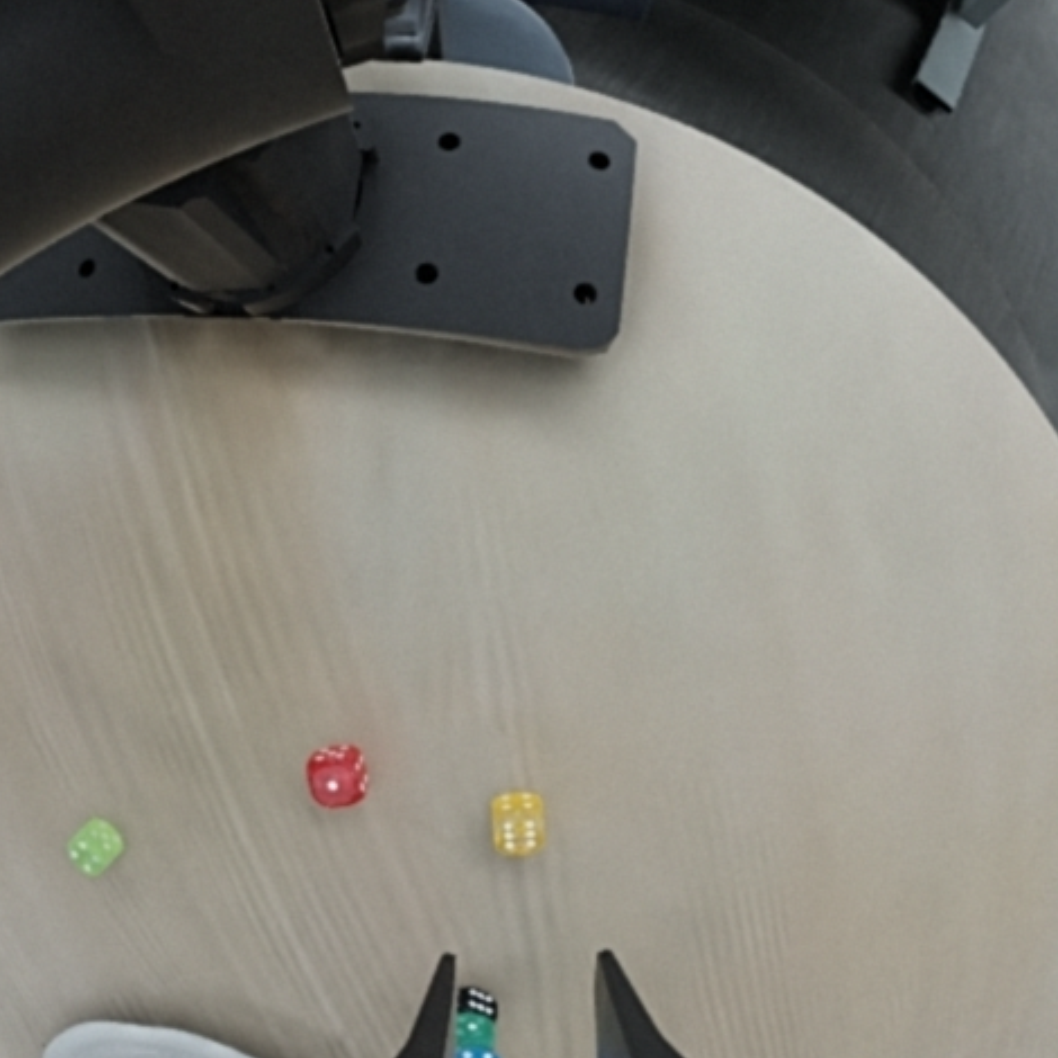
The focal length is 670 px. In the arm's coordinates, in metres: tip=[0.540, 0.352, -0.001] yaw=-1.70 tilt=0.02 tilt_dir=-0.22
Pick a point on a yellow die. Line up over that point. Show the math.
Yellow die: pixel (521, 825)
Where the gripper would land: (514, 839)
Offset right in the image ≈ 0.002 m
Offset up in the image ≈ 0.011 m
Image right, in the arm's axes = (cos(yaw), sin(yaw)) = (cos(-1.70), sin(-1.70)) = (-0.129, -0.992)
Image up, in the arm's axes = (-sin(yaw), cos(yaw)) = (0.992, -0.129)
Move = offset right × image right + offset up × image up = 0.002 × (-0.129, -0.992) + 0.011 × (0.992, -0.129) = (0.011, -0.003) m
Target = tip + move = (0.540, 0.352) + (0.011, -0.003) = (0.551, 0.349) m
Distance to move = √(0.011² + (-0.003)²) = 0.011 m
Lined up before the move (within 0.02 m)? 0.011 < 0.02, so yes
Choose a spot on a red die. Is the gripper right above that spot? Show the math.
Red die: pixel (329, 775)
Where the gripper would land: (514, 839)
Offset right in the image ≈ -0.050 m
Offset up in the image ≈ 0.026 m
Image right, in the arm's axes = (cos(yaw), sin(yaw)) = (cos(-1.70), sin(-1.70)) = (-0.129, -0.992)
Image up, in the arm's axes = (-sin(yaw), cos(yaw)) = (0.992, -0.129)
Move = offset right × image right + offset up × image up = -0.050 × (-0.129, -0.992) + 0.026 × (0.992, -0.129) = (0.032, 0.046) m
Target = tip + move = (0.540, 0.352) + (0.032, 0.046) = (0.572, 0.398) m
Distance to move = √(0.032² + 0.046²) = 0.056 m
Lined up (within 0.02 m)? 0.056 ≥ 0.02, so no
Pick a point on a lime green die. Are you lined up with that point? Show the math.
Lime green die: pixel (93, 845)
Where the gripper would land: (514, 839)
Offset right in the image ≈ -0.131 m
Offset up in the image ≈ -0.005 m
Image right, in the arm's axes = (cos(yaw), sin(yaw)) = (cos(-1.70), sin(-1.70)) = (-0.129, -0.992)
Image up, in the arm's axes = (-sin(yaw), cos(yaw)) = (0.992, -0.129)
Move = offset right × image right + offset up × image up = -0.131 × (-0.129, -0.992) + (-0.005) × (0.992, -0.129) = (0.012, 0.131) m
Target = tip + move = (0.540, 0.352) + (0.012, 0.131) = (0.552, 0.483) m
Distance to move = √(0.012² + 0.131²) = 0.132 m
Lined up (within 0.02 m)? 0.132 ≥ 0.02, so no
